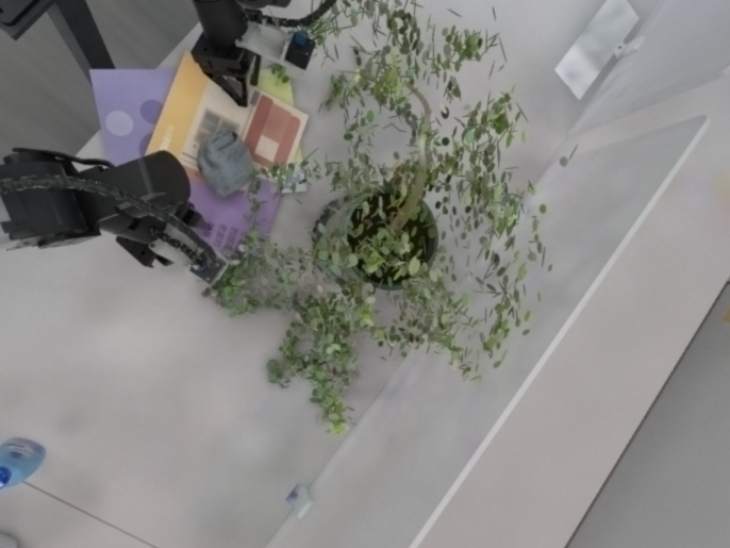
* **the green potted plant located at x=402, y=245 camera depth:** 53.5 centimeters
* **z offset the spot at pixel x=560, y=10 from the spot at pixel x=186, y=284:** 20.6 centimeters
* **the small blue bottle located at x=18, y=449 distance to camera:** 62.6 centimeters
